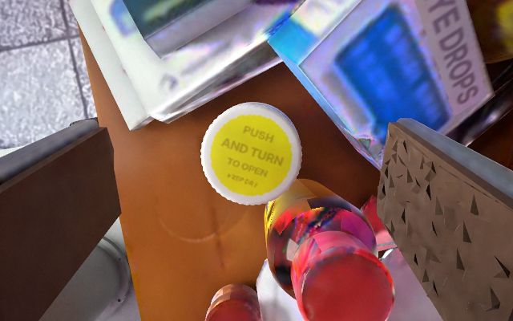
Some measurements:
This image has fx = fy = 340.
Q1. In the tool frame, what's the up-or-down component of the offset to the point at 195,46 from the tool axis? (in m) Return JSON. Use signs: + is up.
A1. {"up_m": 0.028}

Q2. In the tool frame, what's the up-or-down component of the offset to the point at 509,88 from the tool axis? (in m) Return JSON. Positive means up.
A2. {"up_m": 0.006}

Q3. In the tool frame, what's the up-or-down component of the offset to the point at 353,14 from the tool axis? (in m) Return JSON. Use signs: + is up.
A3. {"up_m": 0.039}

Q4. The point at 509,88 is on the left or the right of the end effector? Return JSON.
A4. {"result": "right"}

Q5. How far forward along the tool axis does the point at 353,14 sit relative to the gripper's fingertips? (in m) Return JSON.
A5. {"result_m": 0.042}

